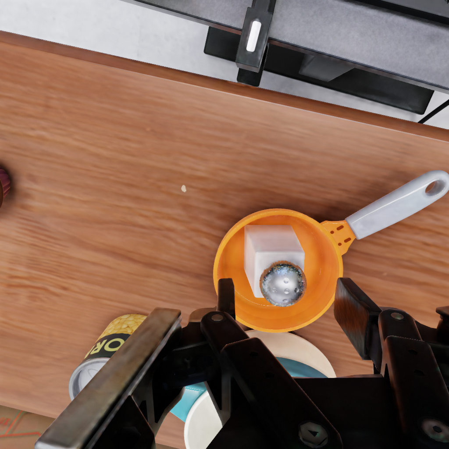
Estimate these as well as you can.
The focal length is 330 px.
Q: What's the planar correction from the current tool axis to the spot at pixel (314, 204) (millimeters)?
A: 37 mm to the right, then 32 mm up
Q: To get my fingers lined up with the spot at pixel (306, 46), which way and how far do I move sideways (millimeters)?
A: 34 mm to the right
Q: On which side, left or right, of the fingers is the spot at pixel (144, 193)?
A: left
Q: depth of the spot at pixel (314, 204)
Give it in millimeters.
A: approximately 239 mm
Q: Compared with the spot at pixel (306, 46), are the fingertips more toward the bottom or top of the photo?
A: bottom
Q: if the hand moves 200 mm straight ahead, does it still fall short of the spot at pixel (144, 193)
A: nope
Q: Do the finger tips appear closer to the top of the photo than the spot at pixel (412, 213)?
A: nope
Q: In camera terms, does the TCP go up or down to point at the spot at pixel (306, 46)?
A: up
